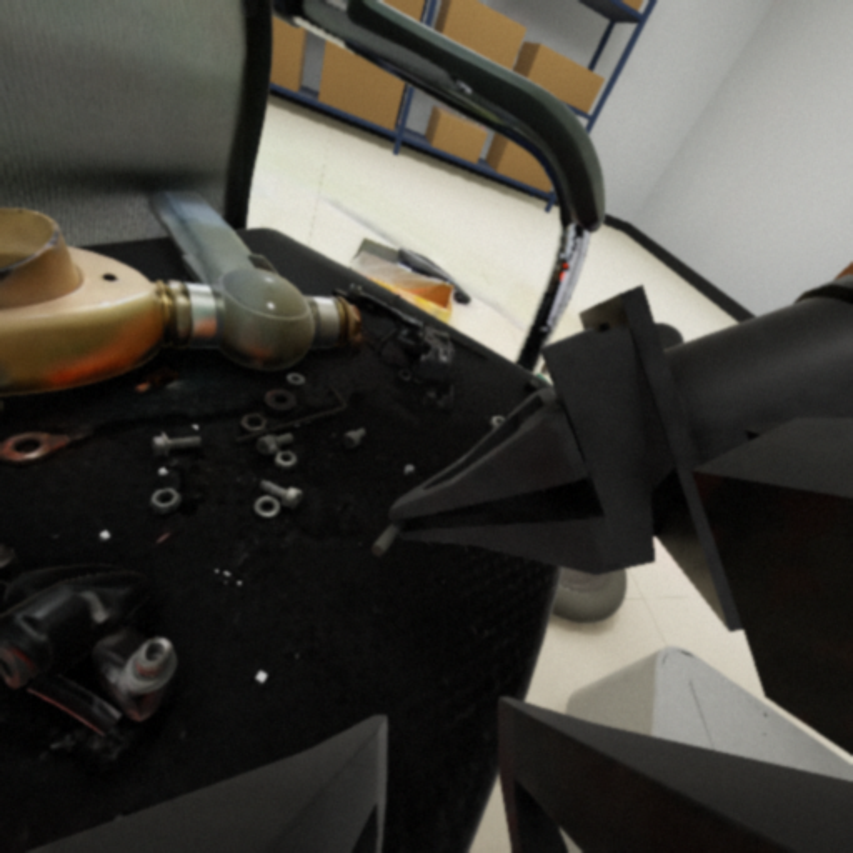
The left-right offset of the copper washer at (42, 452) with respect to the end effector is 17.9cm left.
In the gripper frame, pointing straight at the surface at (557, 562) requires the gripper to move up.
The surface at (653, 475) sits 8.7cm from the gripper's fingertips.
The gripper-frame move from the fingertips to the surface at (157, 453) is 13.8cm left, 6.5cm up and 11.5cm forward.
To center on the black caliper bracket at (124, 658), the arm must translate left.
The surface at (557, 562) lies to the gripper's right.
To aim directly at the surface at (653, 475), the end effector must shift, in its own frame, up.
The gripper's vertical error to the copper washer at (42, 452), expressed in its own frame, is 6.4cm up.
